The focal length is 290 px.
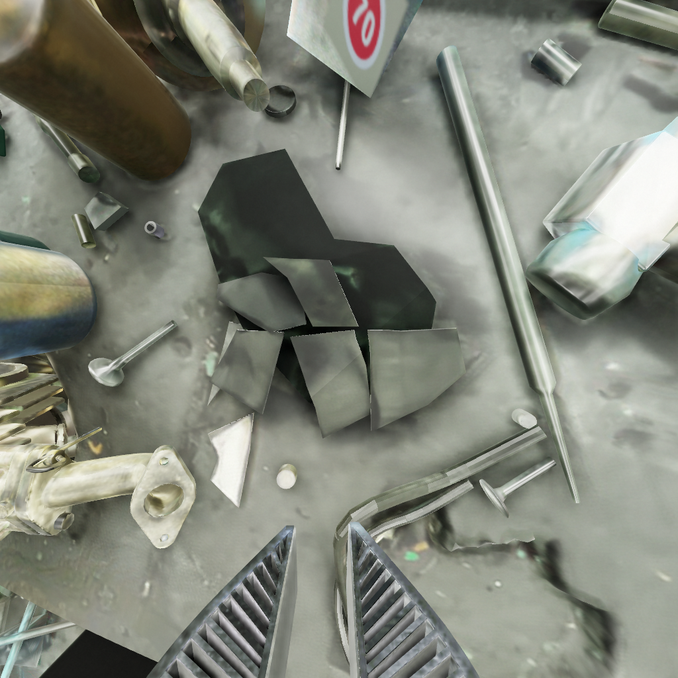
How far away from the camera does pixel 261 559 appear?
0.081m

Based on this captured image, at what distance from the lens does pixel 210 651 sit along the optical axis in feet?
0.201

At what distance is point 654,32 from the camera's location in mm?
157

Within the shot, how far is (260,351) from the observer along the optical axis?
0.163 meters

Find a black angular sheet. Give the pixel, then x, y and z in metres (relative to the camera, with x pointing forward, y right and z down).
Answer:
[259,216], at (0.173, -0.048, -0.074)

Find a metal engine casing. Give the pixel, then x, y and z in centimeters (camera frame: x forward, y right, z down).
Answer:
(32,473), at (15.9, -17.0, 7.5)

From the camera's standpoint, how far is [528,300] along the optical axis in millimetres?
158

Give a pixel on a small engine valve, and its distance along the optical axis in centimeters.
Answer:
[108, 377], 19.0 centimeters

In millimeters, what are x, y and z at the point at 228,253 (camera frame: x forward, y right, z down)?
(180, -70, -54)

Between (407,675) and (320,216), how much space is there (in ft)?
0.591

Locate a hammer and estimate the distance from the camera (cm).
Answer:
(624, 230), 12.7 cm

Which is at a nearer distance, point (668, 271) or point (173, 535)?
point (668, 271)

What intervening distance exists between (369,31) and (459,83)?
0.186ft

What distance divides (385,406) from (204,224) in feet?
0.529

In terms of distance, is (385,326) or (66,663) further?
(66,663)

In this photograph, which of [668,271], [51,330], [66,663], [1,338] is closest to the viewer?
[668,271]

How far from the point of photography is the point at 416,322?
6.49 inches

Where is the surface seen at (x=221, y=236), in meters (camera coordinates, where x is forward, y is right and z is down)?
(0.181, -0.074, -0.065)

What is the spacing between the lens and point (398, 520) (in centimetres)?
18.0

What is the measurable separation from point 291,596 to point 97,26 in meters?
0.235

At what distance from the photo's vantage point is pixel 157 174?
186mm

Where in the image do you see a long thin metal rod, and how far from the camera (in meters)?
[484, 198], 0.163 meters
